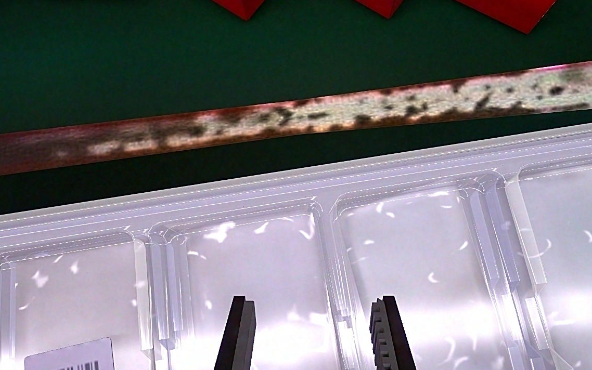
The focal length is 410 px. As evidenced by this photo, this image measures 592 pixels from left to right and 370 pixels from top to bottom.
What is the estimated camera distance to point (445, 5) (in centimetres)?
26.5

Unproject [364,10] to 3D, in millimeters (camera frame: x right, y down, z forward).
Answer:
(45, -114, 267)

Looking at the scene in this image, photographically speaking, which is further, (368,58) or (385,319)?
(368,58)

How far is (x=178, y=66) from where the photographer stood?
262 mm

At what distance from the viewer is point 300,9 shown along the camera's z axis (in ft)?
0.88

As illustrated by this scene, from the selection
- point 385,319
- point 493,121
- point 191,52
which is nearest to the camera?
point 385,319

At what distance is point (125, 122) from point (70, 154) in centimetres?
3.6

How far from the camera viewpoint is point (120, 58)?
265mm

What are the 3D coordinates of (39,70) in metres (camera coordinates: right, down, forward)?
(-0.162, -0.072, 0.265)

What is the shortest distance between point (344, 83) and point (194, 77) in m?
0.09

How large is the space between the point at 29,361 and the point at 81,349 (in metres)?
0.02

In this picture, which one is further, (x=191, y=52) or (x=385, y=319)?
(x=191, y=52)

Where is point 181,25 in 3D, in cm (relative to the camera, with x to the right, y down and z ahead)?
(-7.4, -10.4, 26.9)

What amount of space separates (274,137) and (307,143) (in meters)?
0.02

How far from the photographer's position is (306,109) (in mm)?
248

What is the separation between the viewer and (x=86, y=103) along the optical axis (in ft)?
0.85

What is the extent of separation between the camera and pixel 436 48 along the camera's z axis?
258 millimetres

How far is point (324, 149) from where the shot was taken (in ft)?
0.80

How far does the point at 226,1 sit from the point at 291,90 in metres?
0.07

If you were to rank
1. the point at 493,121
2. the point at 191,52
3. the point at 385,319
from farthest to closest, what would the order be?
1. the point at 191,52
2. the point at 493,121
3. the point at 385,319

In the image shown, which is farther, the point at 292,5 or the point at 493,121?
the point at 292,5

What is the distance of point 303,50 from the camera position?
10.28 inches

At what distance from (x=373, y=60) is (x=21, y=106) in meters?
0.22
